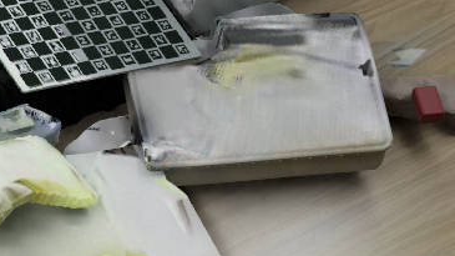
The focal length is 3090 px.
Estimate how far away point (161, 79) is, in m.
3.721
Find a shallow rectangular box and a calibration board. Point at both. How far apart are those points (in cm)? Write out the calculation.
Shallow rectangular box: pixel (198, 118), depth ≈ 369.0 cm
Calibration board: pixel (110, 14), depth ≈ 376.4 cm
Gap in the image plane ≈ 16.2 cm
Depth gap = 376.4 - 369.0 = 7.4 cm
Distance = √(gap in the image plane² + depth gap²) = √(16.2² + 7.4²) = 17.8 cm
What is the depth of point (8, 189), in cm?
354.5
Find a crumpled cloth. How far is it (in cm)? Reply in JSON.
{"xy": [8, 172], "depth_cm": 356.6}
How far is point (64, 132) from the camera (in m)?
3.769
